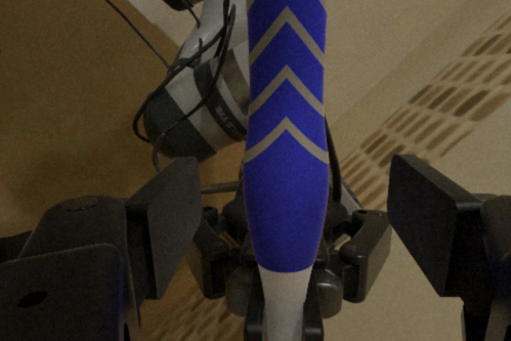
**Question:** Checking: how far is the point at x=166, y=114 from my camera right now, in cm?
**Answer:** 33.3 cm

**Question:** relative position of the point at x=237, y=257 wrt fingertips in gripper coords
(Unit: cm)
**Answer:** 2.6 cm to the left, 5.5 cm down, 4.0 cm forward

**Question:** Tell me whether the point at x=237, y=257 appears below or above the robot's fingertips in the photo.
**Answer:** Below

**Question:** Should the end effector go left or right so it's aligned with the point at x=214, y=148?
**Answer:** Left

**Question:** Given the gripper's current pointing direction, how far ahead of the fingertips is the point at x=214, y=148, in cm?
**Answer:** 25.5 cm

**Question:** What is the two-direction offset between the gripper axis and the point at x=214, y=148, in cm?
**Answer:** 8.1 cm to the left, 5.6 cm down

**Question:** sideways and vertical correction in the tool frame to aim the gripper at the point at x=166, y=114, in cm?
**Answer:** 12.4 cm to the left, 1.3 cm down

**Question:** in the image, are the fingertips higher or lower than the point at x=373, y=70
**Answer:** Lower

